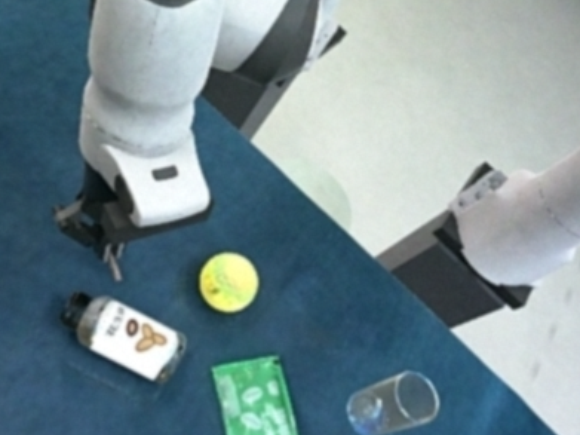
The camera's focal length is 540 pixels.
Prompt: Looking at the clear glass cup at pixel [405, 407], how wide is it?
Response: 5.5 centimetres

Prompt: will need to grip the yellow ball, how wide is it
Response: 6.6 centimetres

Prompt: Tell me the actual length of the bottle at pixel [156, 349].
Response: 10.7 centimetres

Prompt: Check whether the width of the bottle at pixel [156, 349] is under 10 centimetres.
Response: yep

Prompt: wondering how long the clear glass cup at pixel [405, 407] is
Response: 10.9 centimetres

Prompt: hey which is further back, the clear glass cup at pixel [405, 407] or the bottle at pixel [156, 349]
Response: the clear glass cup

